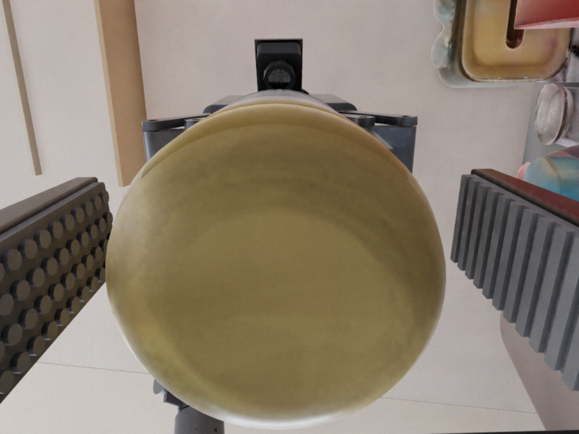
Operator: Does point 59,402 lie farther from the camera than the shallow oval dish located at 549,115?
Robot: yes
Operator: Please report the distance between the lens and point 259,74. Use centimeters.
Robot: 21.5
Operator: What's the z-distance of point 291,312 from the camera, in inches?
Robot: 2.4
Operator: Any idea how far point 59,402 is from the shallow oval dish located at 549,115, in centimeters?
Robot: 115.9
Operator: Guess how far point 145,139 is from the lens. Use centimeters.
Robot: 18.2
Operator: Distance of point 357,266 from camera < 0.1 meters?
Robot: yes
